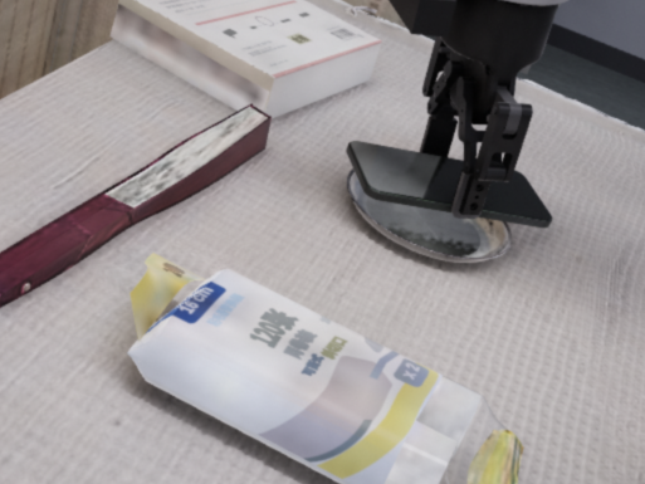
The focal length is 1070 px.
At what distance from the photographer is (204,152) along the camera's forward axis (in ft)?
2.549

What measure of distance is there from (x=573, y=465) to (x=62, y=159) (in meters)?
0.398

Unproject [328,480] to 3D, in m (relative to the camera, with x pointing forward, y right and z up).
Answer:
(0.562, 0.003, -0.125)

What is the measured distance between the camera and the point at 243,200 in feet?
2.575

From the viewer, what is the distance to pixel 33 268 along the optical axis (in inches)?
23.97

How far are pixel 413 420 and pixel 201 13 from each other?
525mm

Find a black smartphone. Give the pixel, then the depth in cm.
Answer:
[370, 161], 81.3 cm

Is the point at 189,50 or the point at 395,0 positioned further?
the point at 189,50

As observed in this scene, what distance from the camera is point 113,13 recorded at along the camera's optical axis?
1478mm

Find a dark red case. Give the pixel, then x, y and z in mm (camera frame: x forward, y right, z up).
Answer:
(62, 245), at (635, -156, -2)

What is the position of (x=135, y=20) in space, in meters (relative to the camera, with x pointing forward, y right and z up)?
(0.937, -0.165, 0.195)

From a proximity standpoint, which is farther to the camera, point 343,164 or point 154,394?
point 343,164

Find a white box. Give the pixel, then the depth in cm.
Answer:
(196, 42), 91.2 cm

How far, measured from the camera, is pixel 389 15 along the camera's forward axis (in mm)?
1350

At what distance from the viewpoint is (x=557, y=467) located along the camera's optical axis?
0.640 metres

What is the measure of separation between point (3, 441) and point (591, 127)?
832 mm

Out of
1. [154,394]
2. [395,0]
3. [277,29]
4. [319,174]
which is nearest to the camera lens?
[154,394]

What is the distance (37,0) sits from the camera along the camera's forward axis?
1.383 meters

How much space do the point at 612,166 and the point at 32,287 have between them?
0.678 metres

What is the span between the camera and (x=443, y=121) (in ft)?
2.766
